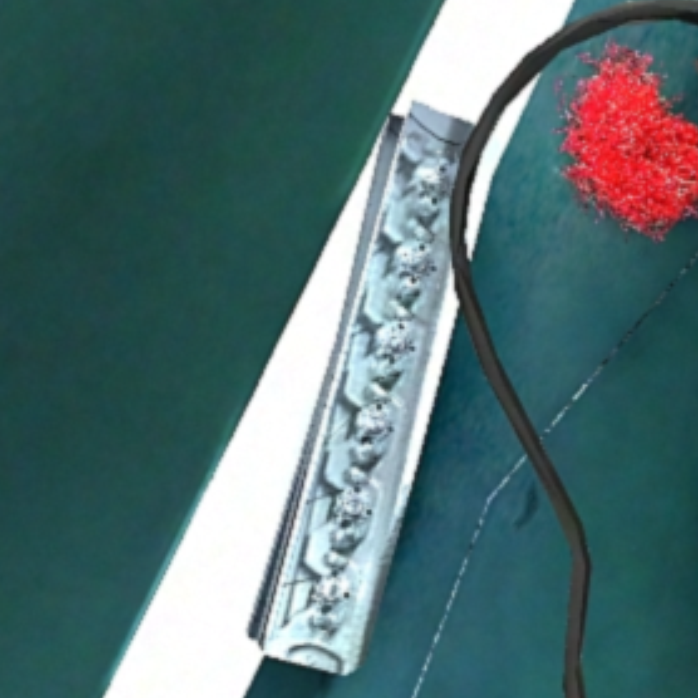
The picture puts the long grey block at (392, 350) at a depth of 32.0 centimetres.
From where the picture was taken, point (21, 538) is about 33.3 centimetres away.
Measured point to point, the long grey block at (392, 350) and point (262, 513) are 8.8 centimetres apart.
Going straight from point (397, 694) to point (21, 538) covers 16.1 centimetres.
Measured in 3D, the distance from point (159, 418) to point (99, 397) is 2.5 centimetres.
